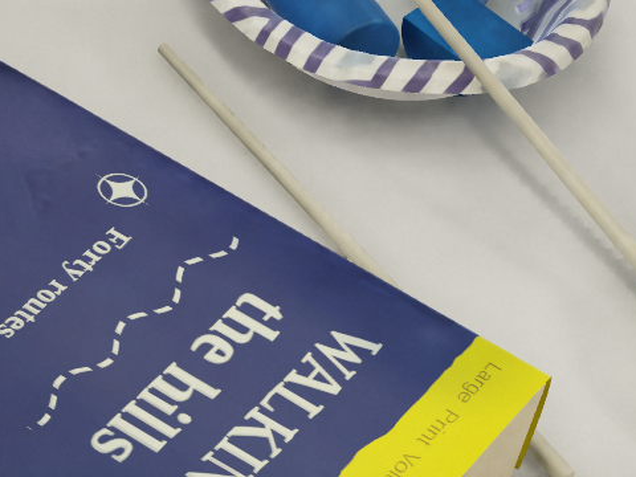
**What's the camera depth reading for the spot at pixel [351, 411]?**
88.0 centimeters

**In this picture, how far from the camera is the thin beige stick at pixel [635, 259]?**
99.2 centimeters

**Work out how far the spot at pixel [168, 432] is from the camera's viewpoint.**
85.8 centimeters

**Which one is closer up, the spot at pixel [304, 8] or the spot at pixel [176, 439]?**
The spot at pixel [176, 439]

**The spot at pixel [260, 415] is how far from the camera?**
87.1 centimeters

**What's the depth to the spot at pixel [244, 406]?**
87.2 centimeters

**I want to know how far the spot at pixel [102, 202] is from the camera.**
92.2 centimeters

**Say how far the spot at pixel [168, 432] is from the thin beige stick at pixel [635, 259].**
20.0 centimeters

